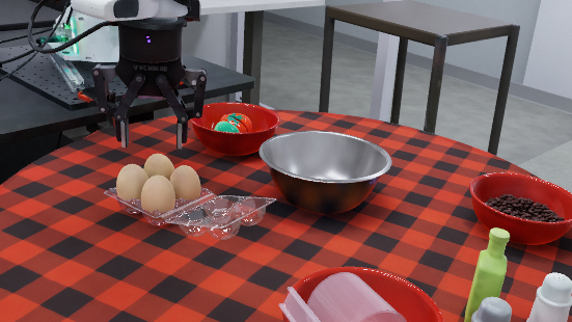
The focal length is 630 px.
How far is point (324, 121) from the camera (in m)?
1.305
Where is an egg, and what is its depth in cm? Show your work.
Position in the image: (163, 193)
Edge pixels: (158, 175), (158, 209)
Apparent size = 209 - 175 = 34 px
Physical size: about 4.5 cm
Depth = focal length * physical size / apparent size = 630 * 4.5 / 34 = 83.4 cm
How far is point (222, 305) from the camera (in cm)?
70.5
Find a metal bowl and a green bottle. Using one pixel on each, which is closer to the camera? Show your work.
Metal bowl: pixel (315, 181), depth: about 85.4 cm
Green bottle: pixel (485, 269), depth: about 67.4 cm
Compare the depths: 67.4 < 85.4
Closer to the camera: green bottle
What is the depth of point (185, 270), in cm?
76.2
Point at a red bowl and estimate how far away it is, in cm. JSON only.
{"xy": [478, 188], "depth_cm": 96.4}
